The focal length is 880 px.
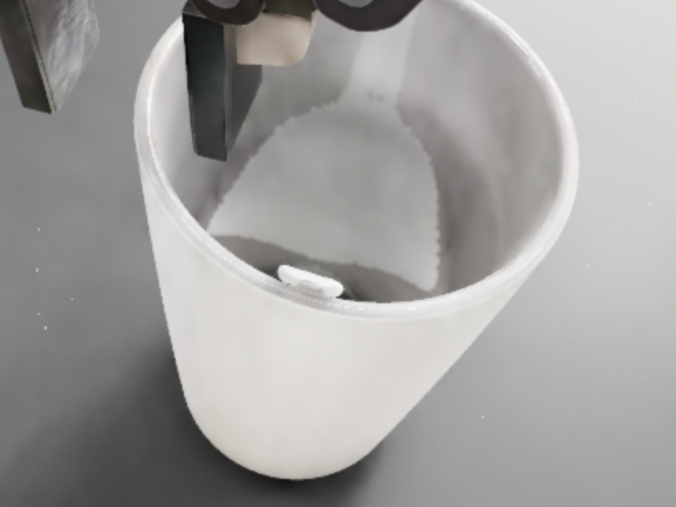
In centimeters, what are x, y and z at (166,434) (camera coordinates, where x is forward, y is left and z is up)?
(26.0, 5.1, -5.3)

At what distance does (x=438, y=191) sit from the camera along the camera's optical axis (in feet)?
0.742

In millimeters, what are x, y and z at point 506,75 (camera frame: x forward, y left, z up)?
(187, -35, 38)

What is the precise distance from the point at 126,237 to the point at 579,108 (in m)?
0.181

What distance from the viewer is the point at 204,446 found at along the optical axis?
260 mm

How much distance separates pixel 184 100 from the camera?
0.606ft

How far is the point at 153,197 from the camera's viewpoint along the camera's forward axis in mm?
153

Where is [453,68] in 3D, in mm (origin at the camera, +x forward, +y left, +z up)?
(198, -26, 42)

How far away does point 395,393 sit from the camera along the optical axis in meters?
0.187

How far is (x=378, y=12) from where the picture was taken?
0.116 metres

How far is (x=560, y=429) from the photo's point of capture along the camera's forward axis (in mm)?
281

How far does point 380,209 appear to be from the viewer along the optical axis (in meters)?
0.249

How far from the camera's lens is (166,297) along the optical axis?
19.1cm
